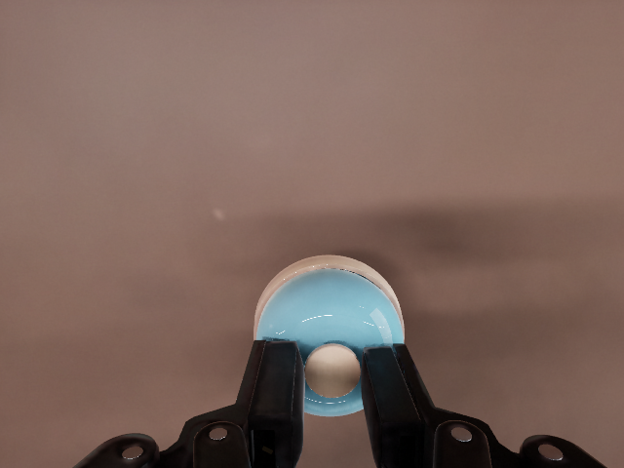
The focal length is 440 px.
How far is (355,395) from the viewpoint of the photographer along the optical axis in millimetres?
168

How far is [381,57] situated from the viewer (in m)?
0.210

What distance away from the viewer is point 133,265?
0.761 feet

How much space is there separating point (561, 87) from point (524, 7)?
1.62 inches

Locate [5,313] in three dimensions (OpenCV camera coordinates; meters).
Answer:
(-0.165, 0.043, 0.238)

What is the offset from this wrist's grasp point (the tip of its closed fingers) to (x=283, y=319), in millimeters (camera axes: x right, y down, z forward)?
(-18, -17, 1)

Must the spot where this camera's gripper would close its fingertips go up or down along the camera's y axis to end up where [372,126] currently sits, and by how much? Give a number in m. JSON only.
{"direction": "up", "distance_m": 0.102}

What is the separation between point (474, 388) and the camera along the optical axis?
0.245 metres

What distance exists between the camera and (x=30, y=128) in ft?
0.716

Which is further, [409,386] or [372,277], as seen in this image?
[372,277]

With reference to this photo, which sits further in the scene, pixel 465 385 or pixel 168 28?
pixel 465 385

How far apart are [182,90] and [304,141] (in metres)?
0.064

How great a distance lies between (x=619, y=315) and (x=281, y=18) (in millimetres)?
231

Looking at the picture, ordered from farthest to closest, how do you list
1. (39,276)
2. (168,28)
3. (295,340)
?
(39,276) → (168,28) → (295,340)

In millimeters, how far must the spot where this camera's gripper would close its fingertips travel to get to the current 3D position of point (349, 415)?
101

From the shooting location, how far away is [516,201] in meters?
0.223

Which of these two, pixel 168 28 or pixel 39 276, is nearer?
pixel 168 28

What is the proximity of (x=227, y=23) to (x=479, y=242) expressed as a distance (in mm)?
164

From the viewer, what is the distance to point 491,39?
0.208m

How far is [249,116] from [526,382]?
0.206 m

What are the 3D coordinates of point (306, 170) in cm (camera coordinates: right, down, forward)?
(-0.3, -3.2, 22.1)

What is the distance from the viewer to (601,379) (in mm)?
243

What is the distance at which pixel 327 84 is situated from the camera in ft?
0.698

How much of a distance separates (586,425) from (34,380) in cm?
31.0

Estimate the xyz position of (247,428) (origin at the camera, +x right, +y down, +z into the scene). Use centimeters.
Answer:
(-1.7, 5.1, 11.6)

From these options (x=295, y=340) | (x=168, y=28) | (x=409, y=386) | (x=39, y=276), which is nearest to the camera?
(x=409, y=386)

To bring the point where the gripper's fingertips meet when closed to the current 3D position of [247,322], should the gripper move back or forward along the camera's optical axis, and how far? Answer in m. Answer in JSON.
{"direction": "forward", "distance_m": 0.074}
